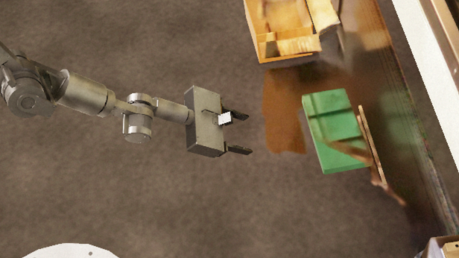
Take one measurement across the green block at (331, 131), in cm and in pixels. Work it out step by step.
Physical span: about 14.6 cm
Endpoints: (312, 137), (358, 124)
Span in the image = sqrt((358 - 312)^2 + (137 - 124)^2) = 48 px
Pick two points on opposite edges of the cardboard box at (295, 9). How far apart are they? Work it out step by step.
Physical span: about 31.5 cm
Endpoints: (247, 22), (330, 0)
Span in the image = sqrt((330 - 247)^2 + (22 - 0)^2) = 86 px
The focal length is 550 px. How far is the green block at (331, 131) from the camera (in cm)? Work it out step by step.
Distance from the camera = focal length * physical span / span in the image = 550 * 14.6 / 48 = 167.3 cm
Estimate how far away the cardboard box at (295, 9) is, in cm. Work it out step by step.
Distance from the camera = focal length * physical span / span in the image = 550 * 31.5 / 86 = 201.5 cm
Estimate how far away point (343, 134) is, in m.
1.673
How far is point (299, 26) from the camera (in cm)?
216.0
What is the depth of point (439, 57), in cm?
108.5
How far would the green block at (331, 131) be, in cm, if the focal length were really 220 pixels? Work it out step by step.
Distance from the camera = focal length * physical span / span in the image = 220 * 14.6 / 48 = 66.9 cm
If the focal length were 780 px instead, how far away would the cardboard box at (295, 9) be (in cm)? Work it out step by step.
Distance from the camera = focal length * physical span / span in the image = 780 * 31.5 / 86 = 285.7 cm
